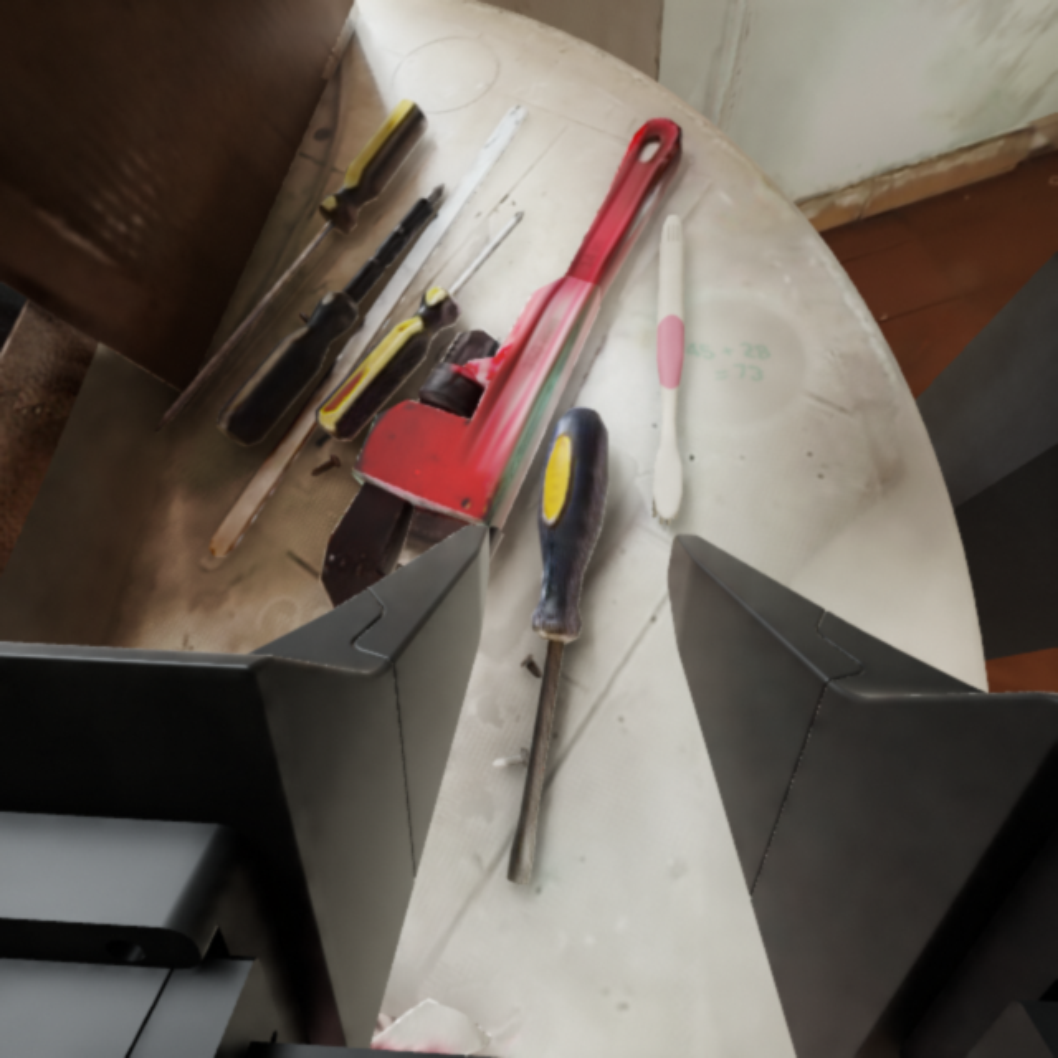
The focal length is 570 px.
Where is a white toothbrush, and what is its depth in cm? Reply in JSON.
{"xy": [670, 341], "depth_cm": 25.5}
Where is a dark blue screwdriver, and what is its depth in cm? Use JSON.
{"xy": [577, 430], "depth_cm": 23.0}
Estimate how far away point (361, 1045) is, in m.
0.062
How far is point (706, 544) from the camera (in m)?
0.100
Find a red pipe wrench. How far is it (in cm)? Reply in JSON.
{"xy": [405, 453], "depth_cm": 23.8}
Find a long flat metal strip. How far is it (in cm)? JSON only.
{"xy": [347, 359], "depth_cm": 28.6}
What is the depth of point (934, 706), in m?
0.045
